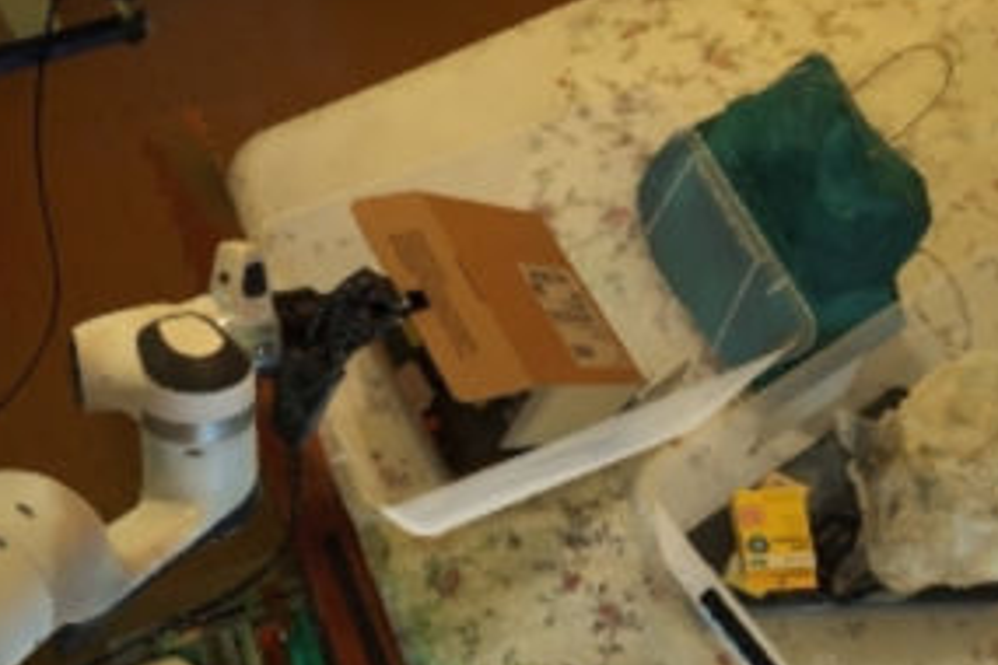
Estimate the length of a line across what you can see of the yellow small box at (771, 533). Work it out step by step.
Real span ≈ 10.9 cm
Endpoints: (765, 490), (780, 587)
Span in the image = √((780 - 765)² + (587 - 490)²) = 98 px
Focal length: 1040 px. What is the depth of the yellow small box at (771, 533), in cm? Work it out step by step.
Distance from the camera = focal length × real span / span in the image = 1040 × 10.9 / 98 = 115.7 cm
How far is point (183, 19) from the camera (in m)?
2.635
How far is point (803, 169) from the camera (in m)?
1.165
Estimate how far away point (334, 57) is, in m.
2.569
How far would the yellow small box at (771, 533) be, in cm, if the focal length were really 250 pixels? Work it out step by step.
Distance from the camera = focal length × real span / span in the image = 250 × 10.9 / 98 = 27.8 cm
